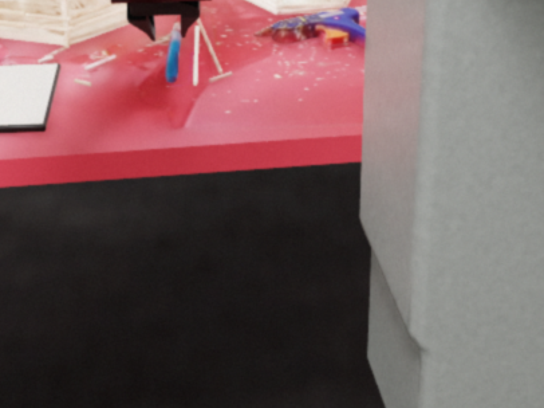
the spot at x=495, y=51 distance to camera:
67.7 cm
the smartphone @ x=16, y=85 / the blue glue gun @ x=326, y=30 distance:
35.9 cm
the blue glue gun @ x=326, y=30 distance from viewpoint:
139.6 cm
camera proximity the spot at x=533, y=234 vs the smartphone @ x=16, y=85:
the spot at x=533, y=234
